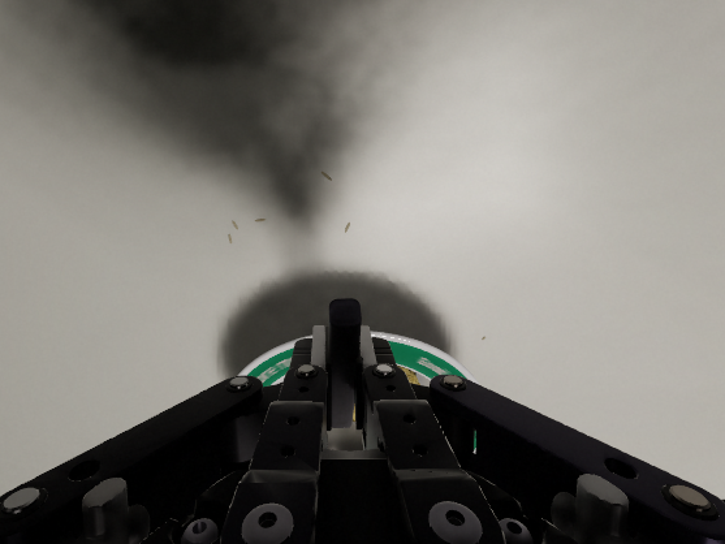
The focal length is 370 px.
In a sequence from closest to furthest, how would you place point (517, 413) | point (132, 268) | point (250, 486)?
point (250, 486)
point (517, 413)
point (132, 268)

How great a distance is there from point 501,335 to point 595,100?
0.506 ft

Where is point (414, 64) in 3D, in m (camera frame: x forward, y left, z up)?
(0.170, -0.024, 0.099)

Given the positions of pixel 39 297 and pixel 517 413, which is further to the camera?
pixel 39 297

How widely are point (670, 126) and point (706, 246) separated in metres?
0.085

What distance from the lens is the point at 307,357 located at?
5.22 inches

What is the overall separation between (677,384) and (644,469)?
0.959 feet

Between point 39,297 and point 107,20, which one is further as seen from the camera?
point 39,297

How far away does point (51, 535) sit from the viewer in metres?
0.063

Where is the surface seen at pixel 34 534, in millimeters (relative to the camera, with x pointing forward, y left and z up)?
(60, 53, -42)

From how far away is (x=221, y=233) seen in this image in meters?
0.216

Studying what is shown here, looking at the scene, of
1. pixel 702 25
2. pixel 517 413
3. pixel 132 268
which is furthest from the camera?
pixel 132 268

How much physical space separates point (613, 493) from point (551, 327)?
0.214 metres

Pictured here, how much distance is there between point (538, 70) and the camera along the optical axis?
0.575 feet

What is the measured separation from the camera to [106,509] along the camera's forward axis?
6.4 cm

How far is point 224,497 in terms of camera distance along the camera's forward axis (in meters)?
0.066

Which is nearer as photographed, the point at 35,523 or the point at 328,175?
the point at 35,523

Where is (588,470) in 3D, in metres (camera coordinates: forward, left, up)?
(0.079, -0.042, -0.037)

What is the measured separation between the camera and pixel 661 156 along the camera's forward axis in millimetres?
204

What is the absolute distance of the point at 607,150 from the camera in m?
0.200

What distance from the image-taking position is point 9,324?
0.248 m

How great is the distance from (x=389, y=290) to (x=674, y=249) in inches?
6.66

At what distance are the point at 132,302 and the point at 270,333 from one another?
0.095 metres
